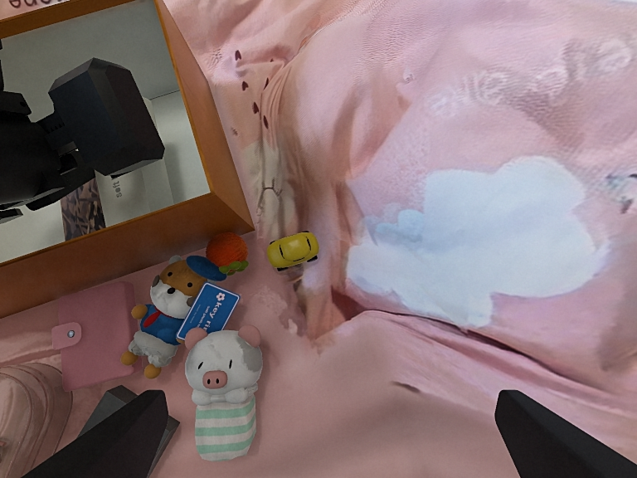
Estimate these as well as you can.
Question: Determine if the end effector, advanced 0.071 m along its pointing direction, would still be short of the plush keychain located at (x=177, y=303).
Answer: Yes.

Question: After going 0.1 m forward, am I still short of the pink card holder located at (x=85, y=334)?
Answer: Yes.

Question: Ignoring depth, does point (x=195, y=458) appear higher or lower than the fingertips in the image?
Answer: Point (x=195, y=458) is lower in the image.

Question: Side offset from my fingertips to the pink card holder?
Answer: Estimate: 0.229 m left.

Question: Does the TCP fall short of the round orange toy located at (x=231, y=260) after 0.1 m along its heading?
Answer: Yes.

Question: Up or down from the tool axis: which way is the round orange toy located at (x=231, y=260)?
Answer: In the gripper's frame, pointing straight at the round orange toy located at (x=231, y=260) requires the gripper to move down.

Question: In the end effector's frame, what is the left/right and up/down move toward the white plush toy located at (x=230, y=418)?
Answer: 0.077 m left and 0.146 m down to line up with the white plush toy located at (x=230, y=418).

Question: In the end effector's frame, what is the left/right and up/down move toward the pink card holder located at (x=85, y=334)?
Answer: The alignment correction needed for the pink card holder located at (x=85, y=334) in the gripper's frame is 0.229 m left and 0.102 m down.

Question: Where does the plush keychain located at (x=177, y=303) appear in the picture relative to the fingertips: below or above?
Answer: In the picture, the plush keychain located at (x=177, y=303) is above the fingertips.

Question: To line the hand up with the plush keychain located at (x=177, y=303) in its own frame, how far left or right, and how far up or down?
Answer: The in-plane displacement from the gripper axis to the plush keychain located at (x=177, y=303) amounts to 0.131 m left and 0.064 m down.

